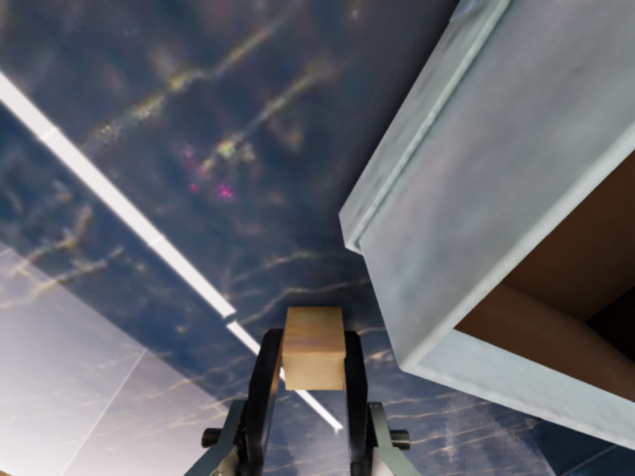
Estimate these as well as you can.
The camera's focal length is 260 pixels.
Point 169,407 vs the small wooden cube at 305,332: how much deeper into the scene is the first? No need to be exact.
Point 169,407 sits 7 centimeters further back.
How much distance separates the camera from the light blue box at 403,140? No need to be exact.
The light blue box at 403,140 sits about 7 centimeters away.
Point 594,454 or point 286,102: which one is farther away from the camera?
Farther: point 594,454
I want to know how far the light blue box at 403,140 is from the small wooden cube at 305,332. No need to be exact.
10 centimeters or so.
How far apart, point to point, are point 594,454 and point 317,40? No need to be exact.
About 27 centimeters apart.
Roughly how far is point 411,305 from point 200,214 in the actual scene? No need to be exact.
I get 10 centimeters.
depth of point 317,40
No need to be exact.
8 centimeters or so.
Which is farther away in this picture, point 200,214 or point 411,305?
It's point 200,214.
